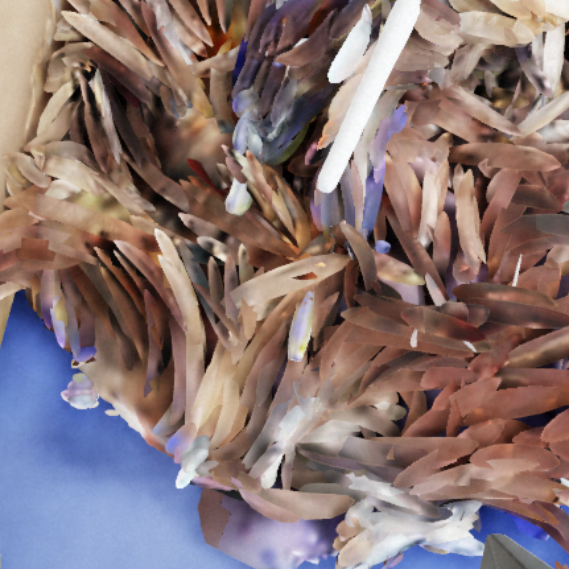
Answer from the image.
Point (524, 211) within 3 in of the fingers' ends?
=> No
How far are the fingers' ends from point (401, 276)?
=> My estimate: 4.0 in.
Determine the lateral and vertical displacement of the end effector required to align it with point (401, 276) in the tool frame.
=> The gripper should go 1.8 in right and 0.8 in up.
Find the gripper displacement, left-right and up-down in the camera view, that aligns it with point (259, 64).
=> Jog 0.1 in right and 3.2 in up.
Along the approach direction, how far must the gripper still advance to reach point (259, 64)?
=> 5.1 in forward.
